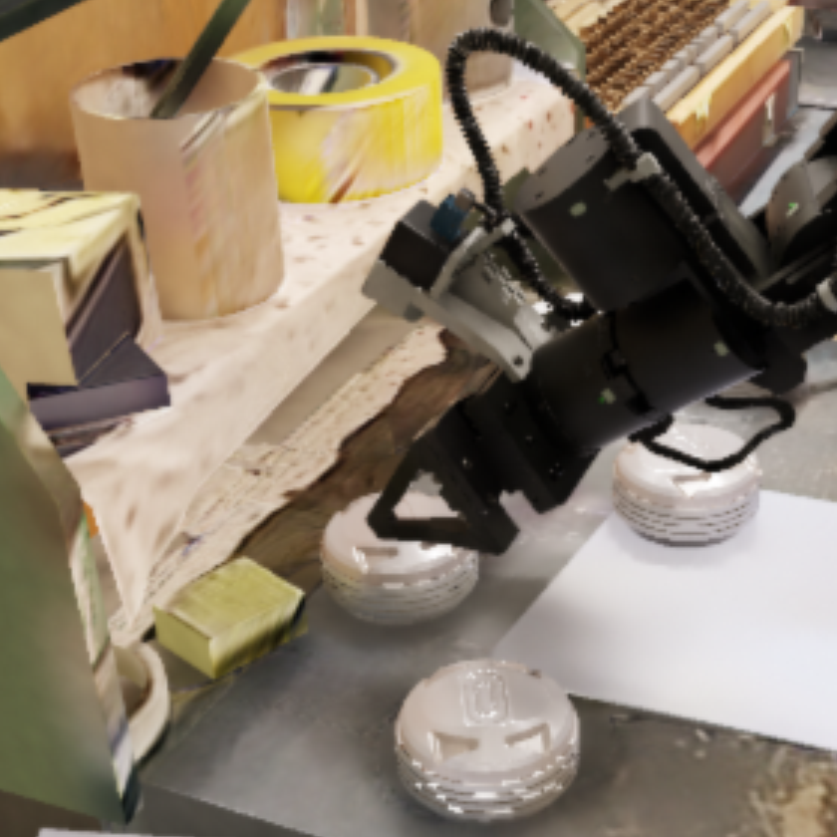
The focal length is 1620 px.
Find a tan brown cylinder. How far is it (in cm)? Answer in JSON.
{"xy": [186, 147], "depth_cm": 71.9}
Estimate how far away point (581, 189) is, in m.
0.66
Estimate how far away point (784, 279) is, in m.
0.67
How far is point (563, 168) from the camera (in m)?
0.68
